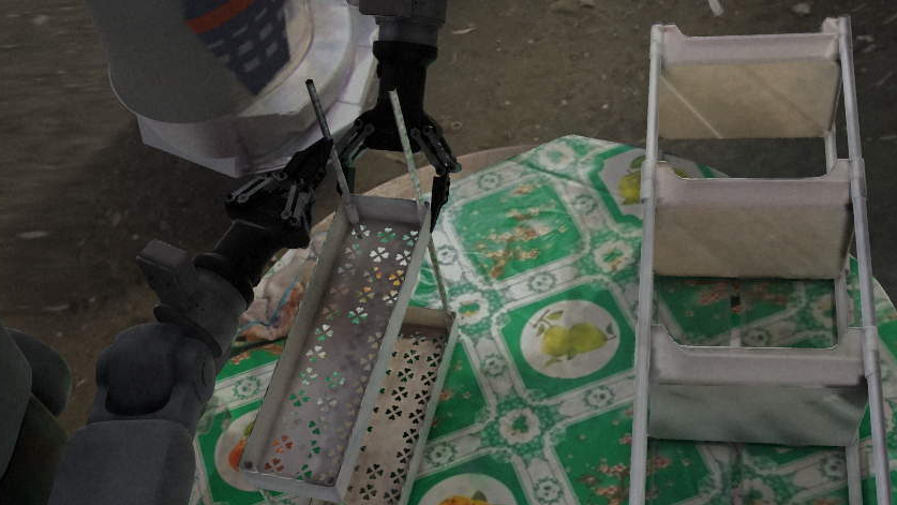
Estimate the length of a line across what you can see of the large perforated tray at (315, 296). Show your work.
Physical size ≈ 10.5 cm
Edge pixels: (290, 327), (389, 360)
Size in pixels = √((389 − 290)² + (360 − 327)²) = 104 px
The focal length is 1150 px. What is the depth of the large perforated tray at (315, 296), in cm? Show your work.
Depth = focal length × physical size / size in pixels = 1150 × 10.5 / 104 = 116.1 cm
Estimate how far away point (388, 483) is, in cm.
130.1
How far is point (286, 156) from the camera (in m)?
2.233
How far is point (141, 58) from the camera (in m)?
2.048
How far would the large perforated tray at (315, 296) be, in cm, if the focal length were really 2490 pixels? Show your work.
Depth = focal length × physical size / size in pixels = 2490 × 10.5 / 104 = 251.4 cm
